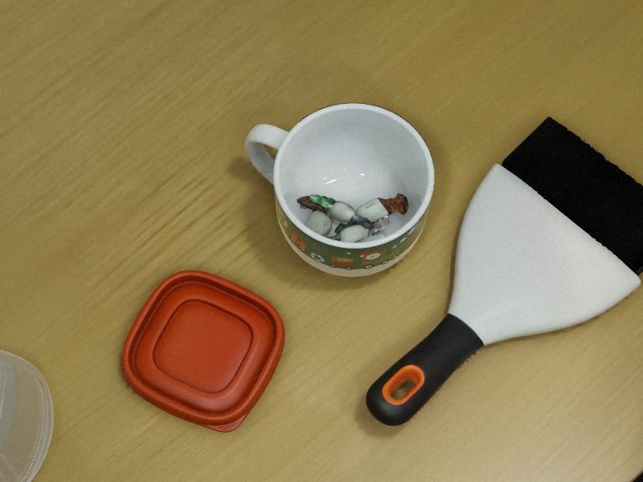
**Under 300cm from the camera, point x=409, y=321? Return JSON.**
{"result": true}

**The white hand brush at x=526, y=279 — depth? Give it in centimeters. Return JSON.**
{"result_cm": 125}

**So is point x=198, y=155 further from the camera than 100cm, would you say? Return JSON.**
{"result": true}

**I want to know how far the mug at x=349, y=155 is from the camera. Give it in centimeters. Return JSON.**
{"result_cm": 130}

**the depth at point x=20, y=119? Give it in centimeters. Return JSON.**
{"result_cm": 133}

